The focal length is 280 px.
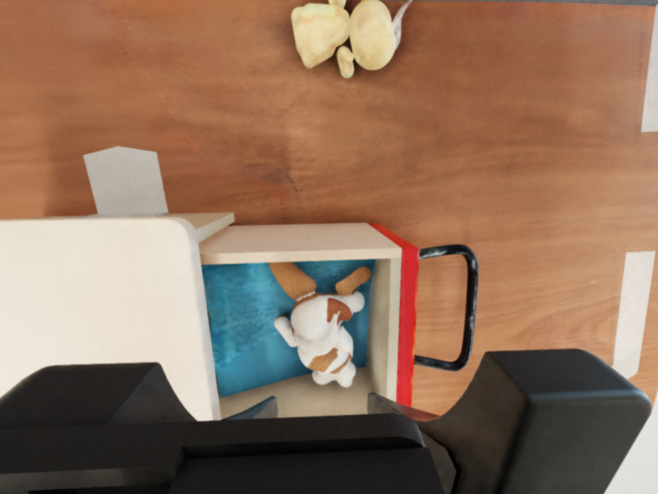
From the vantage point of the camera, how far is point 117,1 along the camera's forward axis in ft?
0.582

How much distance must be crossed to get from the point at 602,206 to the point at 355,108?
9.26 inches

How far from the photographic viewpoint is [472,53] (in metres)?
0.203

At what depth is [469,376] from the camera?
272 mm

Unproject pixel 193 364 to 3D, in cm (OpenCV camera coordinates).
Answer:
(-6.2, 5.3, 12.9)

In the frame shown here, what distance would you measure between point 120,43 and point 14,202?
0.443ft

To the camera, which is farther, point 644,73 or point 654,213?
point 654,213

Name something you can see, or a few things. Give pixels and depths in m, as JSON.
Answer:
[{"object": "plush puppy", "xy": [315, 351], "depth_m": 0.165}]

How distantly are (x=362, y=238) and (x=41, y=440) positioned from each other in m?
0.146

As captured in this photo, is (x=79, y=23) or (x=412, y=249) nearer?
(x=412, y=249)

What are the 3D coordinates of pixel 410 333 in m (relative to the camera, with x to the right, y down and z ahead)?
(0.046, 0.048, 0.155)

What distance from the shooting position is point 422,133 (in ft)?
0.699

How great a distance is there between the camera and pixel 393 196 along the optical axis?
22.3cm

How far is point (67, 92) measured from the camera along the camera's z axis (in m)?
0.187

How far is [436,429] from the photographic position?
2.69 inches

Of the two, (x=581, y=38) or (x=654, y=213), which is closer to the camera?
(x=581, y=38)

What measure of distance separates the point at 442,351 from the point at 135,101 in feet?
1.050

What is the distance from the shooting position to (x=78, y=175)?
0.200 meters
